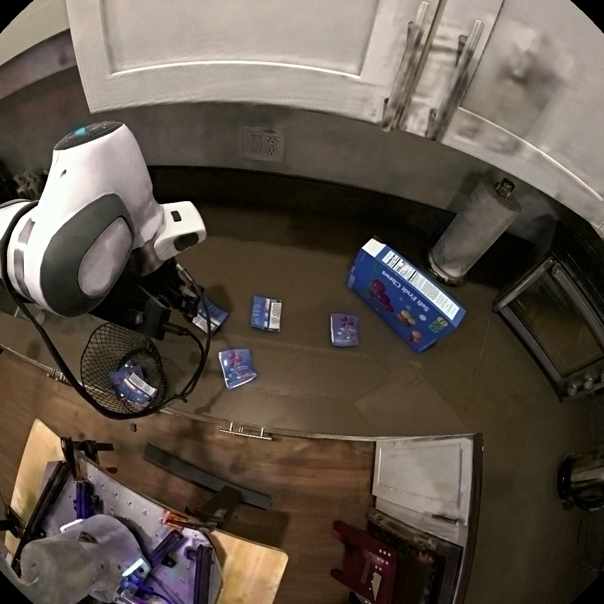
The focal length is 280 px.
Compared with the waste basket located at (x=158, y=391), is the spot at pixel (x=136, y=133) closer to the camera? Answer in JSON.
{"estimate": false}
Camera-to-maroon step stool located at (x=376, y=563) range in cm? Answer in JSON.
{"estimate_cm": 73.8}
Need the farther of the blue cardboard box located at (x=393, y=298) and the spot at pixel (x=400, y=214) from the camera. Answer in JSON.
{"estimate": "spot at pixel (x=400, y=214)"}
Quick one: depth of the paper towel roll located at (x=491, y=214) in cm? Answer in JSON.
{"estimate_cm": 52.3}
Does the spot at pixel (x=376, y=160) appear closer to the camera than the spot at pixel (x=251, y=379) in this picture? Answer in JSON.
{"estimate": false}
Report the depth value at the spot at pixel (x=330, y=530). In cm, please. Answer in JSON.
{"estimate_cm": 108.5}
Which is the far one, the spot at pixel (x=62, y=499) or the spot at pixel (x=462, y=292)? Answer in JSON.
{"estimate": "spot at pixel (x=462, y=292)"}
